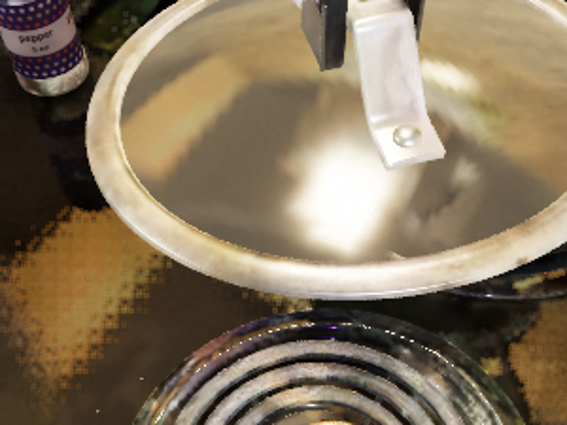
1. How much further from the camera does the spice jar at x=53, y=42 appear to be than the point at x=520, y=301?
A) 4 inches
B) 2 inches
A) 4 inches
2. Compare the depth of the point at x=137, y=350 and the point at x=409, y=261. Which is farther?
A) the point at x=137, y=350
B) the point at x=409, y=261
A) the point at x=137, y=350
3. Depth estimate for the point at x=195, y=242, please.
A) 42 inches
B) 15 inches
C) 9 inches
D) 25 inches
C) 9 inches
